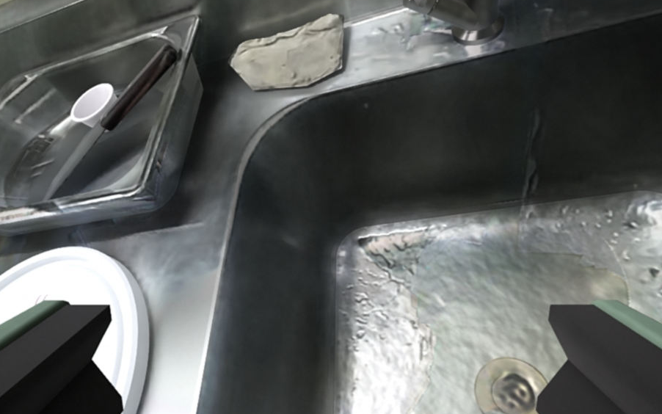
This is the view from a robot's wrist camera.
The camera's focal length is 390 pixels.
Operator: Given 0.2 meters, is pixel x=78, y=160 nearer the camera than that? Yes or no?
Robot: no
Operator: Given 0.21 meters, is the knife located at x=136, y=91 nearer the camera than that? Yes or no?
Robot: no
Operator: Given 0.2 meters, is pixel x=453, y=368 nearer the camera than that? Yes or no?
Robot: no
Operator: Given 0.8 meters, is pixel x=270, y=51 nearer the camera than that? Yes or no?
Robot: yes
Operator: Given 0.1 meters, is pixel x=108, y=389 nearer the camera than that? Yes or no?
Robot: yes
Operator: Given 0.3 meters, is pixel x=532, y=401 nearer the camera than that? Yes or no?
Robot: no
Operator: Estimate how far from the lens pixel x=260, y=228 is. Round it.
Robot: 0.42 meters
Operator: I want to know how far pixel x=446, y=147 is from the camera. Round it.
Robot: 0.48 meters
